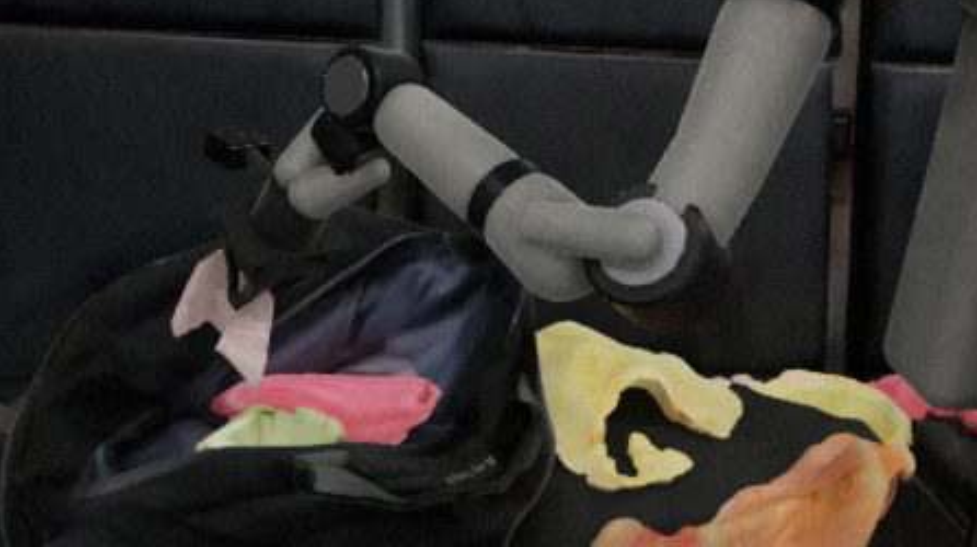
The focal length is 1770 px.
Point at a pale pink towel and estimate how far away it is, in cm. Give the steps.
Position in the image: (211, 285)
Endpoints: (187, 284), (267, 350)
Span in pixels = √((267 - 187)² + (350 - 284)²) = 104 px
Physical span ≈ 8.8 cm
Depth = focal length × physical span / span in pixels = 1770 × 8.8 / 104 = 149.8 cm
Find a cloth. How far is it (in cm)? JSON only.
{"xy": [391, 366], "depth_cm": 172.8}
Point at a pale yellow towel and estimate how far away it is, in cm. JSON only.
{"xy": [570, 353], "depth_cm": 178.4}
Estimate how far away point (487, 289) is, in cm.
171.0
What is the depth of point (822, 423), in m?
1.878
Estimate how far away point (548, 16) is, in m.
1.868
